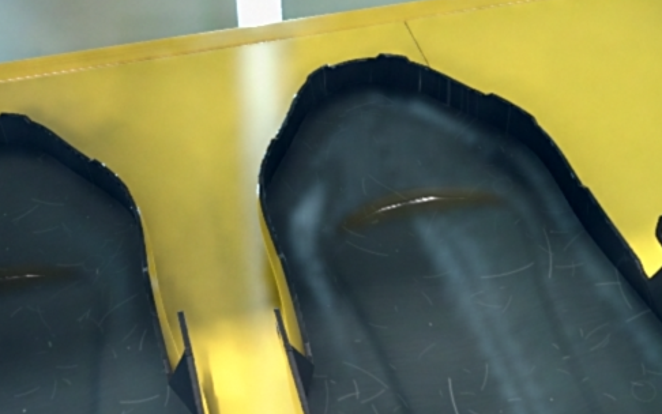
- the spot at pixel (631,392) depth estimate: 0.340 m
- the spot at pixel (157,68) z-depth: 0.488 m
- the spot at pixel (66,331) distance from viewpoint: 0.367 m
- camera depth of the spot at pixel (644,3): 0.530 m
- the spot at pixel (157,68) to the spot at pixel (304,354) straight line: 0.211 m
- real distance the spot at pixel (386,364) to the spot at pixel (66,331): 0.118 m
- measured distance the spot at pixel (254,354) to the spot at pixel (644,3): 0.304 m
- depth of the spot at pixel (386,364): 0.355 m
